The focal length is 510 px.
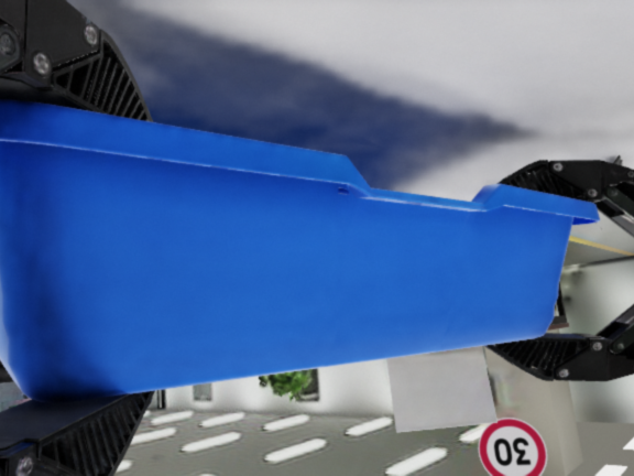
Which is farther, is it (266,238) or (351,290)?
(351,290)

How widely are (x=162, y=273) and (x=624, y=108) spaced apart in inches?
10.68

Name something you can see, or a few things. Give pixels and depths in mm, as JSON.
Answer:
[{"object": "blue bin", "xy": [223, 278], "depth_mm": 167}]

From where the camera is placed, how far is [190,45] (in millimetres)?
190

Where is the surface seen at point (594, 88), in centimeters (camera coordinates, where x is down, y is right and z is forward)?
(-7.6, 14.2, 25.8)

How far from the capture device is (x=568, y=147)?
34.5 cm

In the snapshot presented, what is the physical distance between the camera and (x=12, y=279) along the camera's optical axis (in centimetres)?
13.9

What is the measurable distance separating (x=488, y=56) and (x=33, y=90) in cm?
17.4

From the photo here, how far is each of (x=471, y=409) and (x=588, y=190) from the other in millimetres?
1540

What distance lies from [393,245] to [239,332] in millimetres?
73

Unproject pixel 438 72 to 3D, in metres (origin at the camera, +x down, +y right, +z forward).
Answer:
(-0.074, 0.054, 0.226)

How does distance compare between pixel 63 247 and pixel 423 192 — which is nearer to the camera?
pixel 63 247

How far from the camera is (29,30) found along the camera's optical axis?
115mm

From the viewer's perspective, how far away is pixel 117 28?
6.93 inches

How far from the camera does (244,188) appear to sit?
0.17m

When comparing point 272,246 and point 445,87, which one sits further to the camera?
point 445,87

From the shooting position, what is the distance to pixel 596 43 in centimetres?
21.4

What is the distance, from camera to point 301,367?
0.638ft
